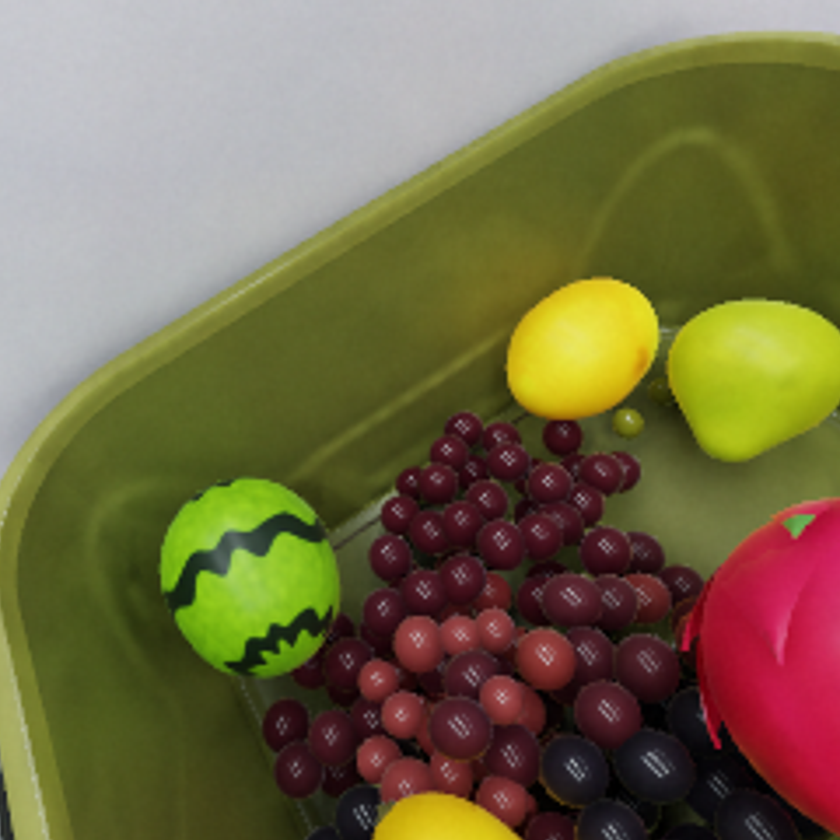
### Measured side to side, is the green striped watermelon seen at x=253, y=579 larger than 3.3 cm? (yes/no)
yes

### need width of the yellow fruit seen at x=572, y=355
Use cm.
It measures about 8.0 cm.

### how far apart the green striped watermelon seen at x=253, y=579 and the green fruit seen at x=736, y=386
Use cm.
21.9 cm or so.

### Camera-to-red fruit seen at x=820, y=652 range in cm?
The red fruit seen at x=820, y=652 sits about 14.5 cm away.

